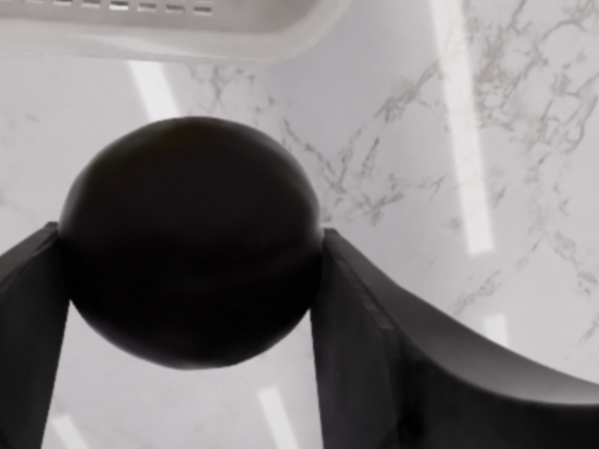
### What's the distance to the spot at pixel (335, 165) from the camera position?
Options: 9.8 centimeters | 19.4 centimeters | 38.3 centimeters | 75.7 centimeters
38.3 centimeters

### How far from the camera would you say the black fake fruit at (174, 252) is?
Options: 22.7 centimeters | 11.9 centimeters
11.9 centimeters

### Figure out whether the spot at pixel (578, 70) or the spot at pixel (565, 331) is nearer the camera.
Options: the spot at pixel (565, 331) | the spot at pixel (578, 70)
the spot at pixel (578, 70)

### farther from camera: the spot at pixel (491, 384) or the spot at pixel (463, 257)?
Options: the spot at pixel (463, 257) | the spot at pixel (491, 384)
the spot at pixel (463, 257)

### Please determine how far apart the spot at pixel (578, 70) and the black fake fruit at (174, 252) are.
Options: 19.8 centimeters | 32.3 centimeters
32.3 centimeters

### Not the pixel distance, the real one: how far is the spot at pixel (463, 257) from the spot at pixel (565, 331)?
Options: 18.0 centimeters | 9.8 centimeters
9.8 centimeters

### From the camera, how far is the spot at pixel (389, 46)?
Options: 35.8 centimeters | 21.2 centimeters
35.8 centimeters

